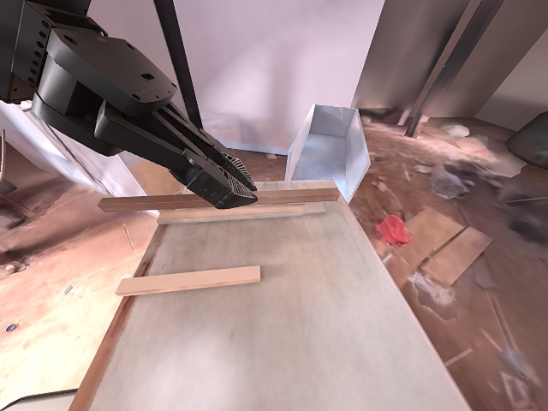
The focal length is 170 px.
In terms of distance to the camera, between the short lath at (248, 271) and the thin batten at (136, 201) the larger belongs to the short lath.
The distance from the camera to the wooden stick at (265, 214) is 323 millimeters.
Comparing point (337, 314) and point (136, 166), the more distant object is point (136, 166).
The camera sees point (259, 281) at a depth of 241 millimeters.
